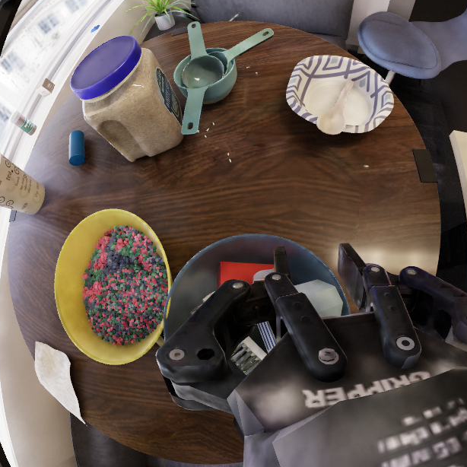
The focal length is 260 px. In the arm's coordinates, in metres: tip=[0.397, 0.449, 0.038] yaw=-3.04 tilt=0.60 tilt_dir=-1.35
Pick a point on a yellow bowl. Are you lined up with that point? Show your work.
Yellow bowl: at (74, 253)
Going straight down, the gripper lands at: (304, 269)
Gap right in the picture ≈ -0.283 m
Gap up in the picture ≈ 0.026 m
Picture right, in the arm's axes = (cos(yaw), sin(yaw)) = (cos(-3.04), sin(-3.04)) = (-0.995, -0.101)
Picture up, in the arm's axes = (-sin(yaw), cos(yaw)) = (0.101, -0.995)
Move = gap right * picture right + gap up * picture up = -0.283 * (-0.995, -0.101) + 0.026 * (0.101, -0.995) = (0.284, 0.003) m
Goal = tip + move = (0.397, 0.449) + (0.284, 0.003) = (0.681, 0.452) m
Distance to move = sqrt(0.284^2 + 0.003^2) = 0.284 m
Lined up (within 0.02 m)? 0.284 >= 0.02, so no
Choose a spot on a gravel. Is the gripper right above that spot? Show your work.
Gravel: at (119, 262)
Going straight down, the gripper lands at: (304, 269)
Gap right in the picture ≈ -0.218 m
Gap up in the picture ≈ 0.017 m
Picture right, in the arm's axes = (cos(yaw), sin(yaw)) = (cos(-3.04), sin(-3.04)) = (-0.995, -0.101)
Picture up, in the arm's axes = (-sin(yaw), cos(yaw)) = (0.101, -0.995)
Move = gap right * picture right + gap up * picture up = -0.218 * (-0.995, -0.101) + 0.017 * (0.101, -0.995) = (0.219, 0.005) m
Goal = tip + move = (0.397, 0.449) + (0.219, 0.005) = (0.616, 0.454) m
Distance to move = sqrt(0.219^2 + 0.005^2) = 0.219 m
Lined up (within 0.02 m)? 0.219 >= 0.02, so no
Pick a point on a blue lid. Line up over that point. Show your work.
Blue lid: at (122, 49)
Going straight down, the gripper lands at: (304, 269)
Gap right in the picture ≈ -0.176 m
Gap up in the picture ≈ 0.231 m
Picture right, in the arm's axes = (cos(yaw), sin(yaw)) = (cos(-3.04), sin(-3.04)) = (-0.995, -0.101)
Picture up, in the arm's axes = (-sin(yaw), cos(yaw)) = (0.101, -0.995)
Move = gap right * picture right + gap up * picture up = -0.176 * (-0.995, -0.101) + 0.231 * (0.101, -0.995) = (0.198, -0.212) m
Goal = tip + move = (0.397, 0.449) + (0.198, -0.212) = (0.595, 0.237) m
Distance to move = sqrt(0.198^2 + (-0.212)^2) = 0.290 m
Lined up already (within 0.02 m)? 0.290 >= 0.02, so no
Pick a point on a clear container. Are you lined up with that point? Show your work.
Clear container: at (124, 119)
Going straight down, the gripper lands at: (304, 269)
Gap right in the picture ≈ -0.191 m
Gap up in the picture ≈ 0.172 m
Picture right, in the arm's axes = (cos(yaw), sin(yaw)) = (cos(-3.04), sin(-3.04)) = (-0.995, -0.101)
Picture up, in the arm's axes = (-sin(yaw), cos(yaw)) = (0.101, -0.995)
Move = gap right * picture right + gap up * picture up = -0.191 * (-0.995, -0.101) + 0.172 * (0.101, -0.995) = (0.207, -0.152) m
Goal = tip + move = (0.397, 0.449) + (0.207, -0.152) = (0.604, 0.297) m
Distance to move = sqrt(0.207^2 + (-0.152)^2) = 0.257 m
Lined up (within 0.02 m)? 0.257 >= 0.02, so no
